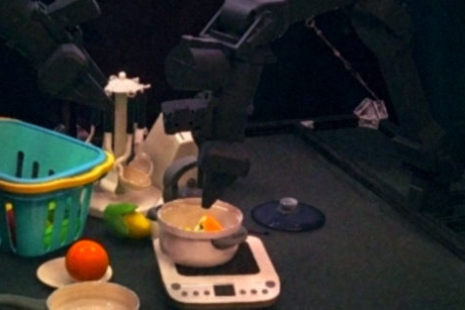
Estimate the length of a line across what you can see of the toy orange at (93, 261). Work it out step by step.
Physical size ≈ 4.7 cm
Edge pixels: (73, 261), (108, 261)
Apparent size = 108 − 73 = 35 px
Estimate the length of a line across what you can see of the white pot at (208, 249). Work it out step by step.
Physical size ≈ 11.9 cm
Edge pixels: (159, 232), (247, 232)
Apparent size = 247 − 159 = 88 px
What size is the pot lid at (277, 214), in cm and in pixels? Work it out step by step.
Physical size ≈ 11.4 cm
Edge pixels: (251, 214), (324, 214)
Apparent size = 324 − 251 = 73 px
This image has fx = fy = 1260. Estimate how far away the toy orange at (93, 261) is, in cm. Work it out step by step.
Depth = focal length × physical size ÷ apparent size = 1260 × 4.7 ÷ 35 = 169.2 cm
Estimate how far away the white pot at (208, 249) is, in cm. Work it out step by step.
Depth = focal length × physical size ÷ apparent size = 1260 × 11.9 ÷ 88 = 170.4 cm
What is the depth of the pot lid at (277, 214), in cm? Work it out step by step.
Depth = focal length × physical size ÷ apparent size = 1260 × 11.4 ÷ 73 = 196.8 cm
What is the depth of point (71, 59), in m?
1.473
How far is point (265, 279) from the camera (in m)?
1.674
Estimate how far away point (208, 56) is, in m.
1.582
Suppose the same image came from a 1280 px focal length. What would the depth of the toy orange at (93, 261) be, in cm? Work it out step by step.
Depth = focal length × physical size ÷ apparent size = 1280 × 4.7 ÷ 35 = 171.9 cm
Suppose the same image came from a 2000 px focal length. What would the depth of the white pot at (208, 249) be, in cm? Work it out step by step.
Depth = focal length × physical size ÷ apparent size = 2000 × 11.9 ÷ 88 = 270.5 cm
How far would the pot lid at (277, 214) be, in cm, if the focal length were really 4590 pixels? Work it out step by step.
Depth = focal length × physical size ÷ apparent size = 4590 × 11.4 ÷ 73 = 716.8 cm
